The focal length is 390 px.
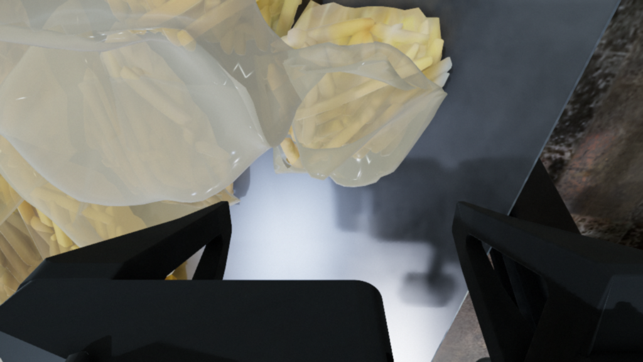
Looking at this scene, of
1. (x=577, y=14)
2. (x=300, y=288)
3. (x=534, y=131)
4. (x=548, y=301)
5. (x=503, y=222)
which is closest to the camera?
(x=300, y=288)

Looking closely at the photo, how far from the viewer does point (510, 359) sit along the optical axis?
0.383ft

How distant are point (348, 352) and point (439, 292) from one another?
34.3cm

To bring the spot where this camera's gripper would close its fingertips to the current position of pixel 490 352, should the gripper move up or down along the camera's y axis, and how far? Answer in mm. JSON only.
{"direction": "down", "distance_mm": 42}

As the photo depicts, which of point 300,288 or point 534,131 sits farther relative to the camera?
point 534,131

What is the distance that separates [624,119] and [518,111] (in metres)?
1.179

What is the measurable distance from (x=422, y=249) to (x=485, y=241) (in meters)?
0.219

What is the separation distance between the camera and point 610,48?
3.347 ft

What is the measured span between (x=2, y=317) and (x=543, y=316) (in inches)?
4.54

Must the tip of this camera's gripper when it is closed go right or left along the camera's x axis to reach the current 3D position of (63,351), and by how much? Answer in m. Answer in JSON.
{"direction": "left", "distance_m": 0.051}

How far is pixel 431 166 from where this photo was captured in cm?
28.3

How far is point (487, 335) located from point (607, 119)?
1306 millimetres

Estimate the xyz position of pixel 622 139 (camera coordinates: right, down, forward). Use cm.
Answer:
(91.2, -12.7, 117.8)

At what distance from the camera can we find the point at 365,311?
67 mm

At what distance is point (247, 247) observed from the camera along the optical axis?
0.364m

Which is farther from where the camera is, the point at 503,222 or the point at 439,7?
the point at 439,7

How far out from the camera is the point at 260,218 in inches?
13.29

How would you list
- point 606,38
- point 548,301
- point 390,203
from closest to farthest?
point 548,301 < point 390,203 < point 606,38

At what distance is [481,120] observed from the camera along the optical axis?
25.5 centimetres

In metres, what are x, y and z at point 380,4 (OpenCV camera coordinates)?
(0.033, -0.099, 0.217)

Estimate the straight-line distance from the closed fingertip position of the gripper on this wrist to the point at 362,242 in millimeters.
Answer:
194

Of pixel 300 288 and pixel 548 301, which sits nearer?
pixel 300 288

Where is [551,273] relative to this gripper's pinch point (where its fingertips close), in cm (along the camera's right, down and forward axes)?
(4.7, 0.9, -6.2)

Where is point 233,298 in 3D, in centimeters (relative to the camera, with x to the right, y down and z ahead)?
(-1.6, 2.2, 7.1)

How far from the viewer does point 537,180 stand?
726mm

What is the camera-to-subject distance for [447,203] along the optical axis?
30.3 centimetres

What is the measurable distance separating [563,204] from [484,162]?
50.8 cm
